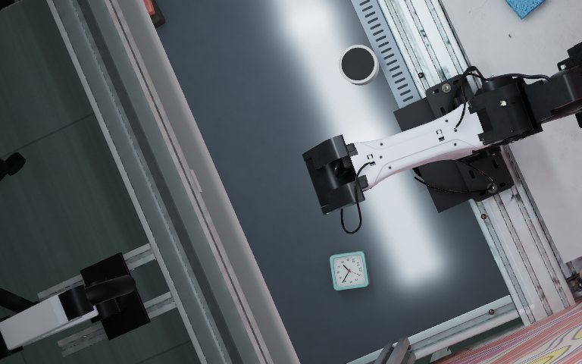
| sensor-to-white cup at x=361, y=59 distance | 1.79 m |
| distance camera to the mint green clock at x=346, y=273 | 1.82 m |
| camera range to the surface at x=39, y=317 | 1.62 m |
